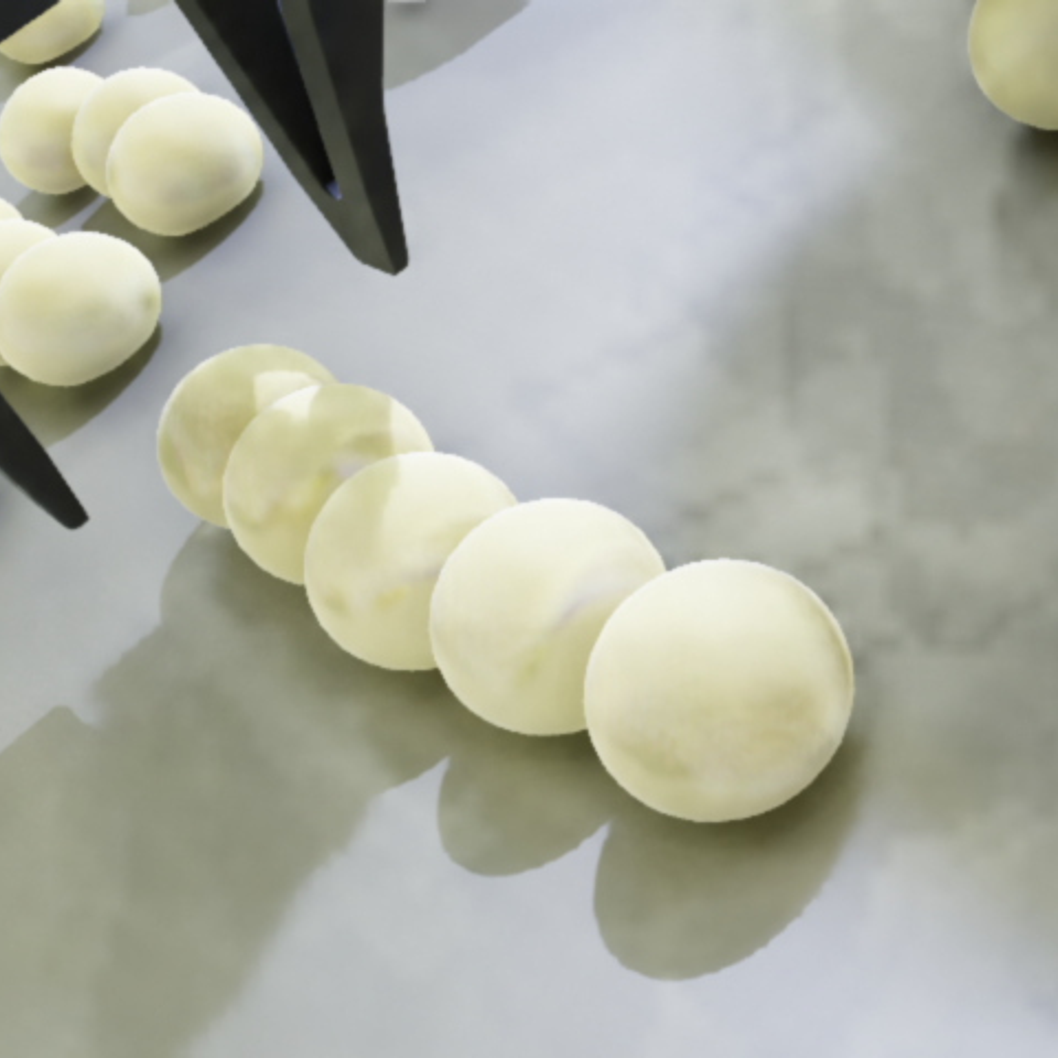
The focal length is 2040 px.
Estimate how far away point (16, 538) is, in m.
0.38
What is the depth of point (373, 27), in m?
0.30
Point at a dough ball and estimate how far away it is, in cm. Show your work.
Pixel: (221, 159)
Endpoints: (112, 196), (254, 125)
Apparent span = sqrt((254 - 112)**2 + (196 - 125)**2) = 159 px
Physical span ~ 3.4 cm
Distance = focal length * physical span / apparent span = 2040 * 3.4 / 159 = 43.6 cm
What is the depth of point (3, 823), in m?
0.31
